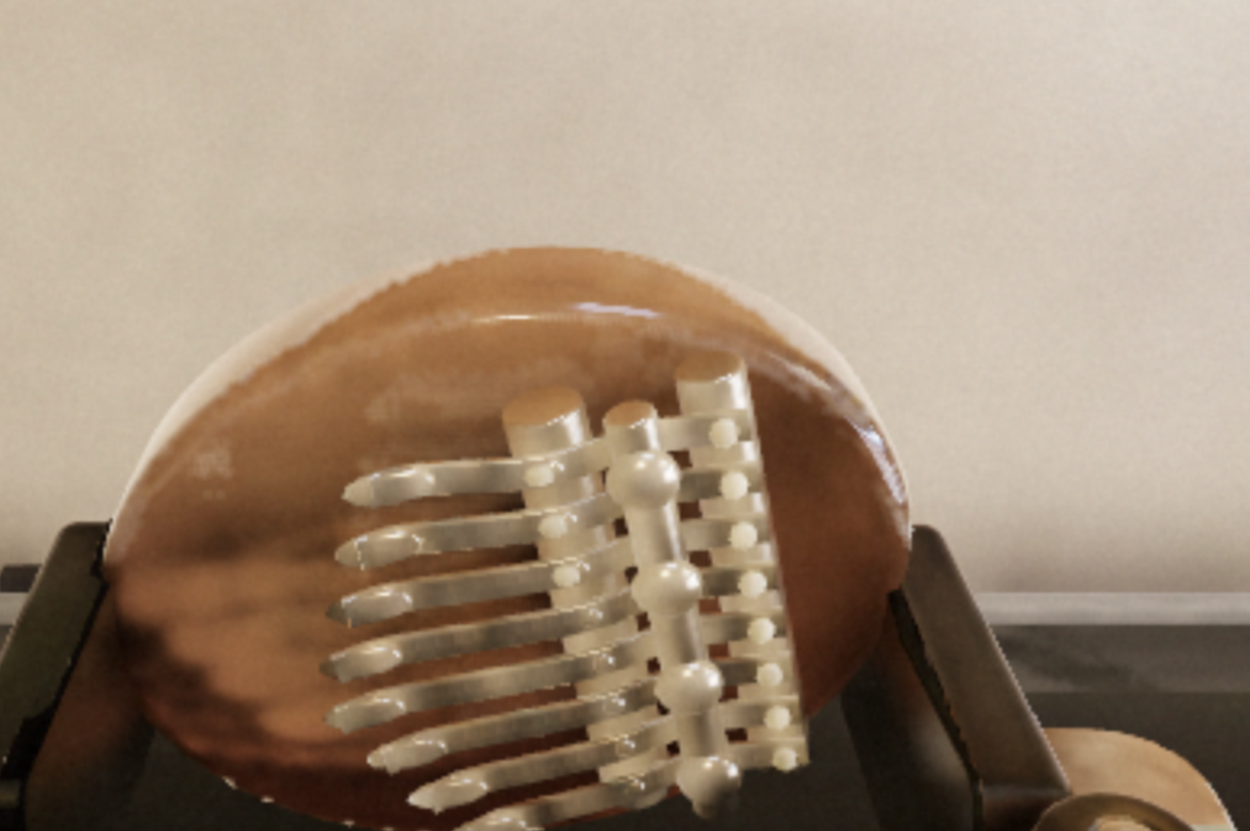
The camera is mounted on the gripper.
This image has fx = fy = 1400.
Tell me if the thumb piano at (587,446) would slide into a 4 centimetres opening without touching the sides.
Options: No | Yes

No

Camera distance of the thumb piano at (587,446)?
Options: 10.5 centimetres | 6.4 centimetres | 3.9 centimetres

10.5 centimetres

